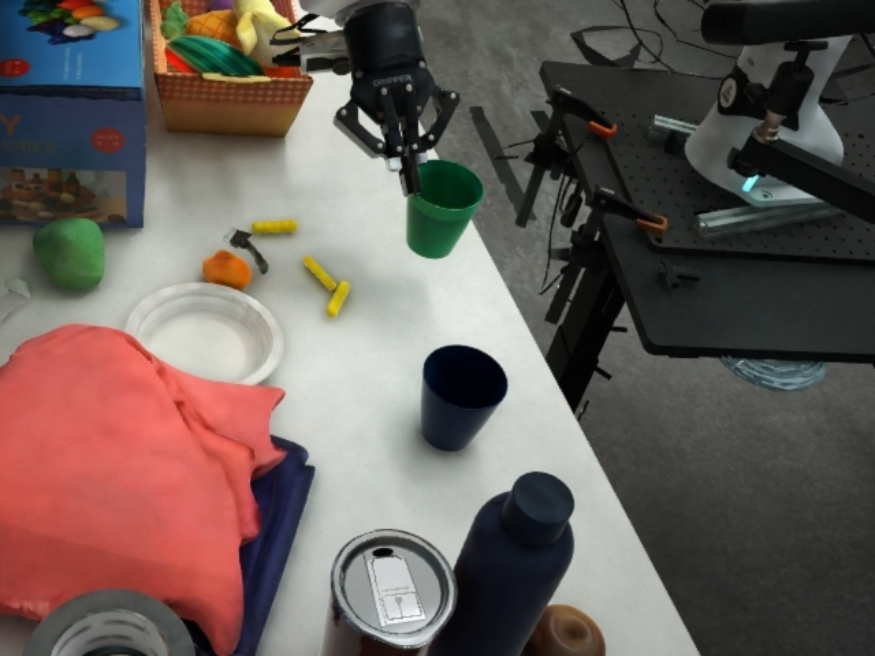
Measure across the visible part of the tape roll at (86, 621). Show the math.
True size ≈ 9.3 cm
Opposite edges: (41, 622), (182, 622)
Apparent size = 182 - 41 = 141 px
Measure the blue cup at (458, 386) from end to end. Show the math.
True size ≈ 10.0 cm
Opposite edges: (423, 437), (483, 352)
Apparent size = √((483 - 423)² + (437 - 352)²) = 104 px
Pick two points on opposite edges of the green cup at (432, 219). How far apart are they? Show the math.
True size ≈ 10.3 cm
Opposite edges: (415, 253), (460, 164)
Apparent size = √((460 - 415)² + (253 - 164)²) = 100 px
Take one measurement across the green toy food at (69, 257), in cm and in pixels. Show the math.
True size ≈ 7.2 cm
Opposite edges: (69, 217), (69, 289)
Apparent size = 289 - 217 = 72 px
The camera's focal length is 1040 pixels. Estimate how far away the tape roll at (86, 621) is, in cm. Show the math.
Depth = focal length · true size / apparent size = 1040 · 9.3 / 141 = 68.6 cm
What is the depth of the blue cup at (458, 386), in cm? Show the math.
Depth = focal length · true size / apparent size = 1040 · 10.0 / 104 = 100.0 cm
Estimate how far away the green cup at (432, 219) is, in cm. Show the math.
Depth = focal length · true size / apparent size = 1040 · 10.3 / 100 = 107.1 cm
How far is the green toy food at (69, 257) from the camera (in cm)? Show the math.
Depth = focal length · true size / apparent size = 1040 · 7.2 / 72 = 104.0 cm
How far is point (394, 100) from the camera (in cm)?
102.5
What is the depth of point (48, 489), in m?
0.81
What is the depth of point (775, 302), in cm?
132.1
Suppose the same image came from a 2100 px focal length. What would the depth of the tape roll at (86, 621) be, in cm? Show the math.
Depth = focal length · true size / apparent size = 2100 · 9.3 / 141 = 138.5 cm
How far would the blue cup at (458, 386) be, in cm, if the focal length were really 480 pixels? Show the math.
Depth = focal length · true size / apparent size = 480 · 10.0 / 104 = 46.2 cm
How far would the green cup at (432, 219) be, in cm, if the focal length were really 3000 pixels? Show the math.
Depth = focal length · true size / apparent size = 3000 · 10.3 / 100 = 309.0 cm
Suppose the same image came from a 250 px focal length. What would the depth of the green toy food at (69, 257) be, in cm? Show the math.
Depth = focal length · true size / apparent size = 250 · 7.2 / 72 = 25.0 cm
